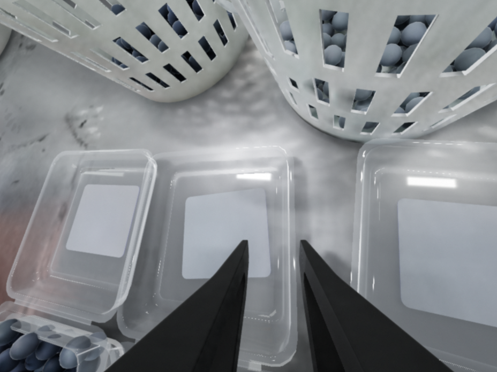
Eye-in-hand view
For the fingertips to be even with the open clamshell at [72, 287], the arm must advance 2.9 cm.
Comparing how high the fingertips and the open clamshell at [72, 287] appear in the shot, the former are higher.
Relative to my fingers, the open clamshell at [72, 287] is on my left.
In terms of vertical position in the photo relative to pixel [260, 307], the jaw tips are further up.
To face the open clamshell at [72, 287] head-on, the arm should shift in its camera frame down.
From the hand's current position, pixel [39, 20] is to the left.
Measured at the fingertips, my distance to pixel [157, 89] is 15.6 cm.
